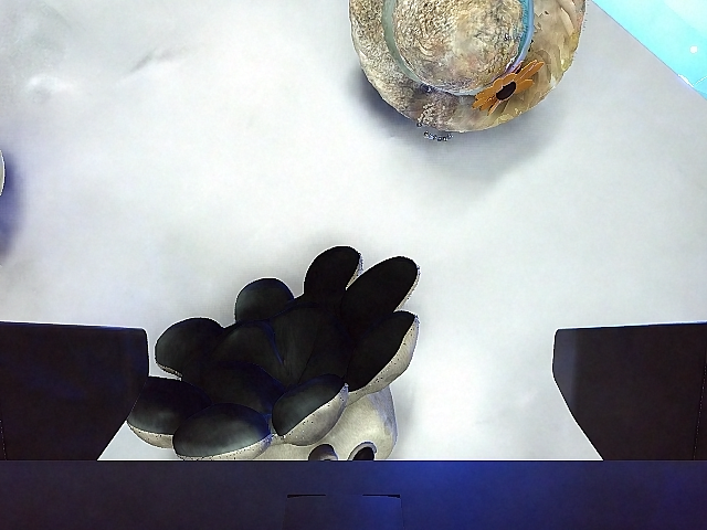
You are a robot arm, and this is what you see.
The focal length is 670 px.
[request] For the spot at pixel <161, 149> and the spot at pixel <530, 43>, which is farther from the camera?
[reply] the spot at pixel <161, 149>
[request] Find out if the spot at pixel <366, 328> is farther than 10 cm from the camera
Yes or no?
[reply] yes
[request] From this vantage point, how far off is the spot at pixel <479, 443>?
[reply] 23.6 cm
